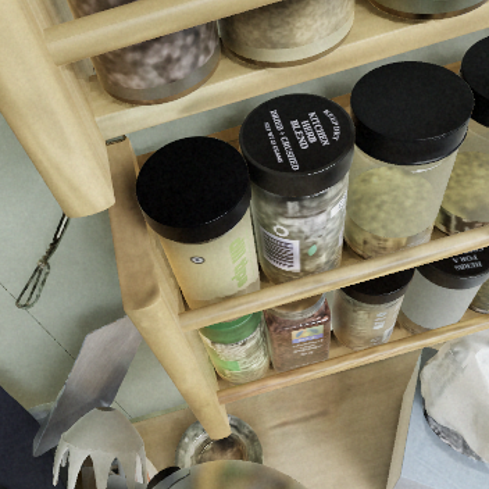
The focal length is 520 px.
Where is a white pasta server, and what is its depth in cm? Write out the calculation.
Location: (86, 436)
Endpoints: (55, 453), (145, 453)
Apparent size = 145 - 55 = 90 px
True size ≈ 5.1 cm
Distance = focal length × true size / apparent size = 520 × 5.1 / 90 = 29.5 cm
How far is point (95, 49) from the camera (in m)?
0.13
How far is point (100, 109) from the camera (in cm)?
17.6
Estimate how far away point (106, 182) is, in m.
0.16
